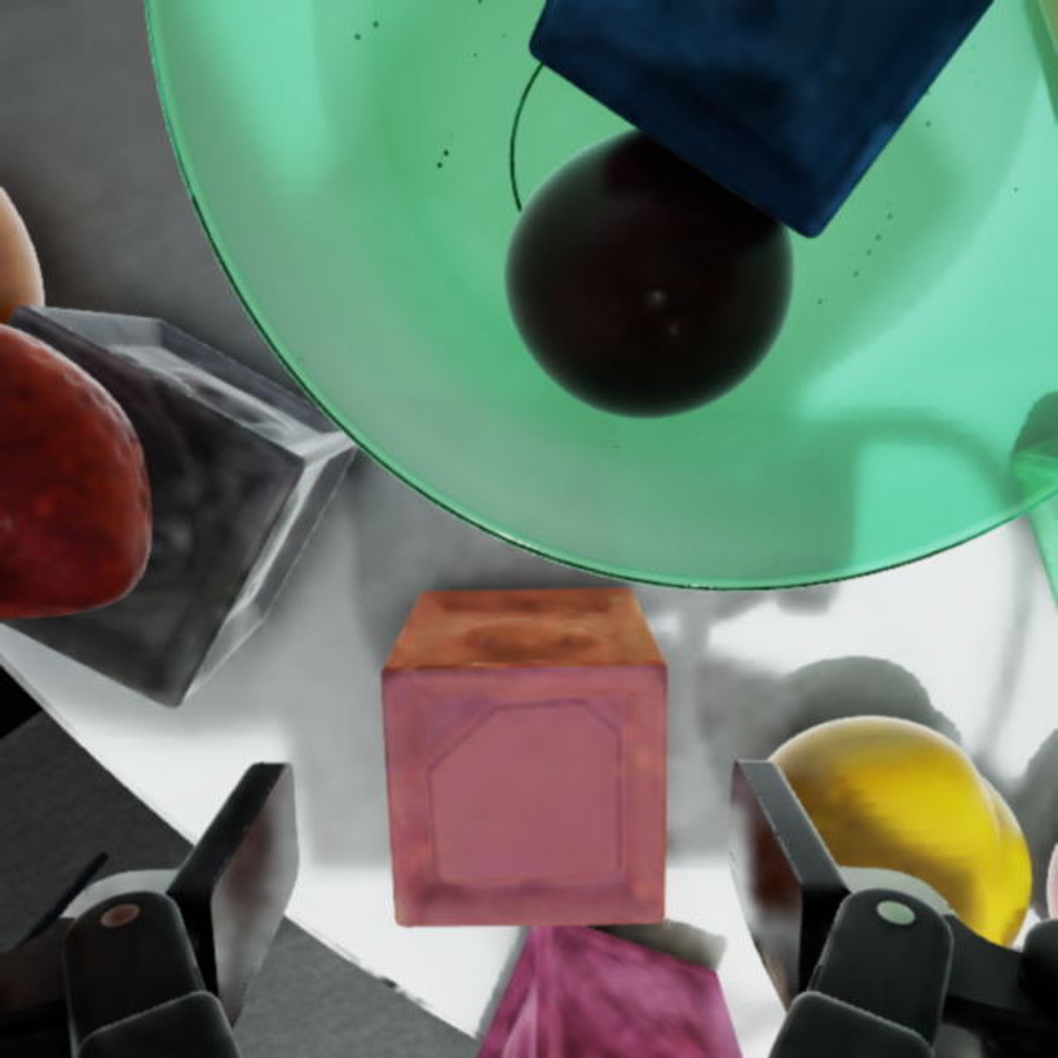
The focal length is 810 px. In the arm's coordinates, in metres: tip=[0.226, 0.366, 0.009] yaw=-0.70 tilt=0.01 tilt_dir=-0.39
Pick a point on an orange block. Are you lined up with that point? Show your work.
Orange block: pixel (561, 710)
Where the gripper would land: (517, 766)
Offset right in the picture ≈ 0.008 m
Offset up in the picture ≈ 0.011 m
Picture right, in the arm's axes = (cos(yaw), sin(yaw)) = (cos(-0.70), sin(-0.70)) = (0.765, -0.644)
Picture up, in the arm's axes = (-sin(yaw), cos(yaw)) = (0.644, 0.765)
Move = offset right * picture right + offset up * picture up = 0.008 * (0.765, -0.644) + 0.011 * (0.644, 0.765) = (0.013, 0.003) m
Goal = tip + move = (0.226, 0.366) + (0.013, 0.003) = (0.239, 0.369) m
Distance to move = sqrt(0.013^2 + 0.003^2) = 0.013 m
Lined up (within 0.02 m)? 0.013 < 0.02, so yes
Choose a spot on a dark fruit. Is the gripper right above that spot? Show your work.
Dark fruit: pixel (620, 242)
Where the gripper would land: (517, 766)
Offset right in the picture ≈ 0.017 m
Offset up in the picture ≈ 0.094 m
Picture right, in the arm's axes = (cos(yaw), sin(yaw)) = (cos(-0.70), sin(-0.70)) = (0.765, -0.644)
Picture up, in the arm's axes = (-sin(yaw), cos(yaw)) = (0.644, 0.765)
Move = offset right * picture right + offset up * picture up = 0.017 * (0.765, -0.644) + 0.094 * (0.644, 0.765) = (0.074, 0.061) m
Goal = tip + move = (0.226, 0.366) + (0.074, 0.061) = (0.300, 0.427) m
Distance to move = sqrt(0.074^2 + 0.061^2) = 0.096 m
Lined up (within 0.02 m)? 0.096 >= 0.02, so no
